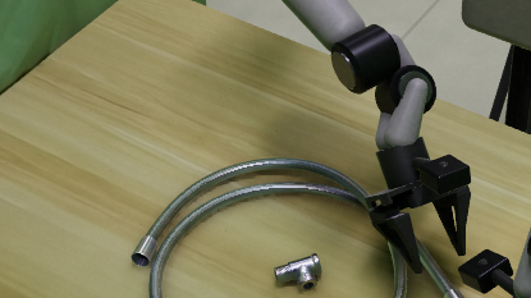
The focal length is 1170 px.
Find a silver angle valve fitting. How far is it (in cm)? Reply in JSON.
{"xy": [297, 269], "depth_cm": 139.6}
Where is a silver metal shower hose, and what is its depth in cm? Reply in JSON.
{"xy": [177, 233], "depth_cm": 143.7}
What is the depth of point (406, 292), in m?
1.392
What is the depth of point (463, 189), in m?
1.334
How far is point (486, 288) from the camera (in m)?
1.202
